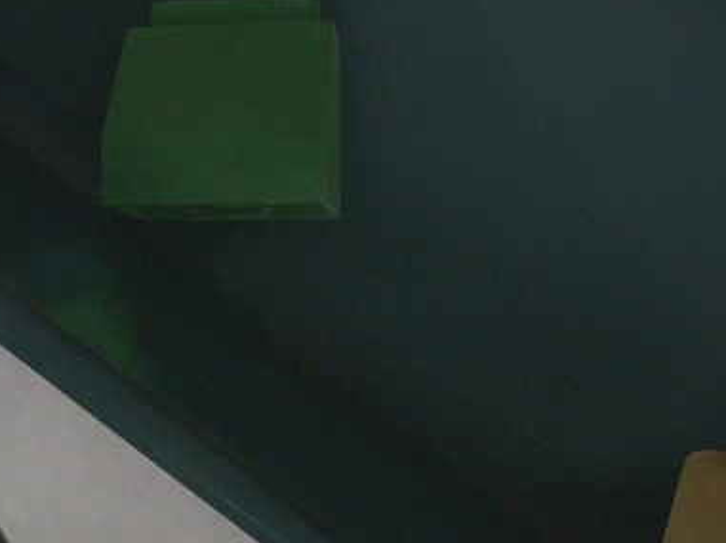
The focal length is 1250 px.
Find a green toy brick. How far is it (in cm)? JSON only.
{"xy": [201, 103], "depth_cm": 17.7}
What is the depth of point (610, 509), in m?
0.190
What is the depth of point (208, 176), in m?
0.172
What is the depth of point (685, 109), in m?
0.192
